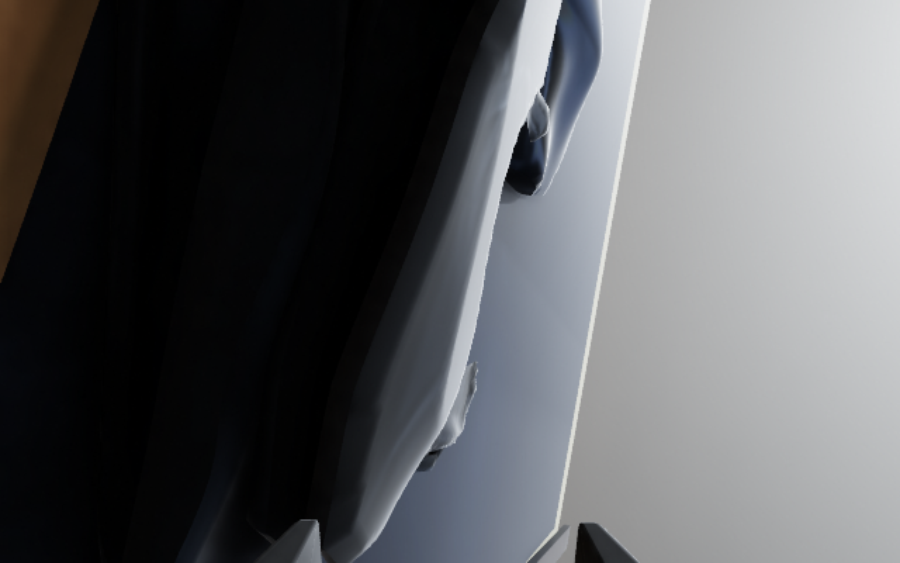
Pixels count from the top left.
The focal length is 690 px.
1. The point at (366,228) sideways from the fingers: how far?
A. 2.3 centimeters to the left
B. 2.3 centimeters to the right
A
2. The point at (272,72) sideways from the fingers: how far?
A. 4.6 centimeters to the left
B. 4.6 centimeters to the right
A
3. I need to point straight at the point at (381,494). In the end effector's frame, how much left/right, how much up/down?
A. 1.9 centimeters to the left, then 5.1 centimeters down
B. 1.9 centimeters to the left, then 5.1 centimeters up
A
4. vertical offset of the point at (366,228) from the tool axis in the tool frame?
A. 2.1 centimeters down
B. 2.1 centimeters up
B
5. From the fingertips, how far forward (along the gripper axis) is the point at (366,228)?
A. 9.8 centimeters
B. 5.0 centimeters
A
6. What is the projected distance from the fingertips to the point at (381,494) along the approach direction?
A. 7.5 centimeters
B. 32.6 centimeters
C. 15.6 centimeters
A
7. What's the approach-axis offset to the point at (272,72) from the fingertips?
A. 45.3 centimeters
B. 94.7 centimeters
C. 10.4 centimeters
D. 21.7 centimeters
C
